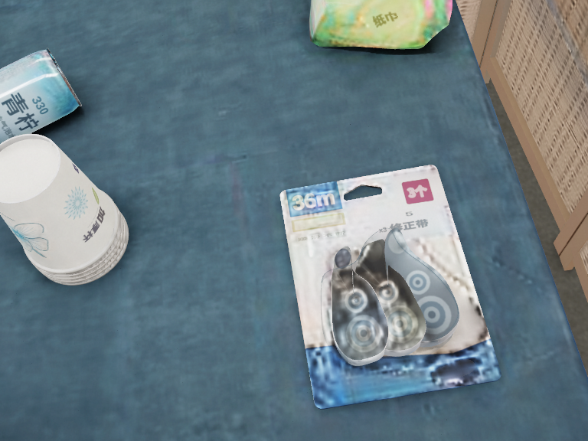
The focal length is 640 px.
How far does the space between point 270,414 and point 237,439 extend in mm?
26

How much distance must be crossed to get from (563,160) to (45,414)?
39.98 inches

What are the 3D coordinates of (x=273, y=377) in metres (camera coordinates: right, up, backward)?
(-0.013, -0.105, -0.428)

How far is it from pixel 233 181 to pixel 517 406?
26.0cm

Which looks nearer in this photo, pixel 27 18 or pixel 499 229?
pixel 499 229

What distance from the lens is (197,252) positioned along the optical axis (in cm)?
47.9

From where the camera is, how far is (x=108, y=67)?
0.579 meters

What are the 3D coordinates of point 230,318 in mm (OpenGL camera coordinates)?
(-45, -69, -451)

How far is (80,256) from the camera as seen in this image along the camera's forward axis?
0.449 metres

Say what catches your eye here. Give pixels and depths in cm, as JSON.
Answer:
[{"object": "paper cup", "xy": [102, 273], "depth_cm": 47.5}]

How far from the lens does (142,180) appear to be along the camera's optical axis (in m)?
0.516

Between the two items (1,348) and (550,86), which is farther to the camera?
(550,86)

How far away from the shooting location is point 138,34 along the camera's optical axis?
1.955 feet

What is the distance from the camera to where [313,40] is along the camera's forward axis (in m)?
0.567

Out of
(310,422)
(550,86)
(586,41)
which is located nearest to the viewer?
(310,422)

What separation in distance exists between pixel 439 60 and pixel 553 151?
75.1 centimetres

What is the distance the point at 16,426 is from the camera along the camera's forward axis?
42.9 centimetres

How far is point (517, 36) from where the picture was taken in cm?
125.8
